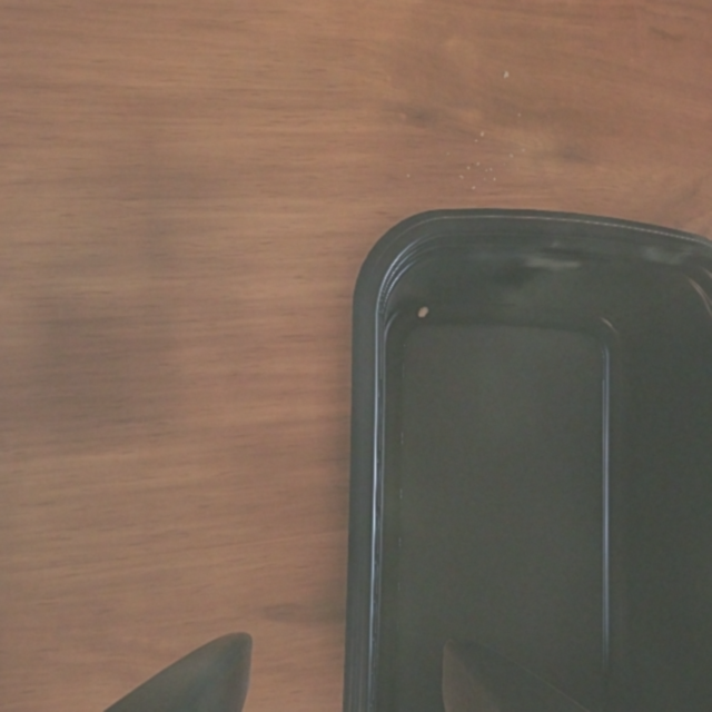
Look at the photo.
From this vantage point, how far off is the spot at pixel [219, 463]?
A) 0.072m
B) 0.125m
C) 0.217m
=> C
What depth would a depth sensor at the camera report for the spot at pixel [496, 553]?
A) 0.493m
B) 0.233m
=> B
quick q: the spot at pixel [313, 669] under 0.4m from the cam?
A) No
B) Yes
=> B
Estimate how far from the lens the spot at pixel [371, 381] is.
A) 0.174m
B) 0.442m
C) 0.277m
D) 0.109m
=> A
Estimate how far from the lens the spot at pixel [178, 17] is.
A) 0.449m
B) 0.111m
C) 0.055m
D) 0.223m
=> D
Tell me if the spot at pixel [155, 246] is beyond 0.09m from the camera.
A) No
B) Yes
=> B
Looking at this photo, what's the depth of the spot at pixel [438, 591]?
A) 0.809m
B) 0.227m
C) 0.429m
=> B
